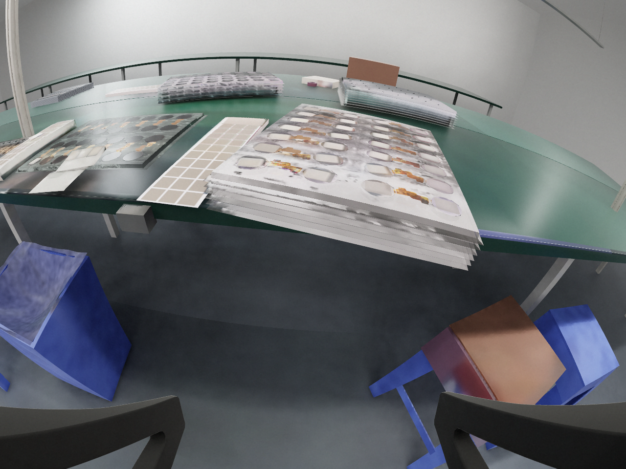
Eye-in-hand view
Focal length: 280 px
* **the post near (27, 125) depth value:** 486 millimetres.
* **the dark grey tray near (186, 123) depth value:** 564 millimetres.
* **distance camera to the blue bin near (45, 299):** 523 millimetres.
* **direct distance the blue bin near (45, 299)–the dark grey tray near (186, 123):** 662 millimetres.
* **the off-white flat rectangle near (71, 168) depth:** 330 millimetres.
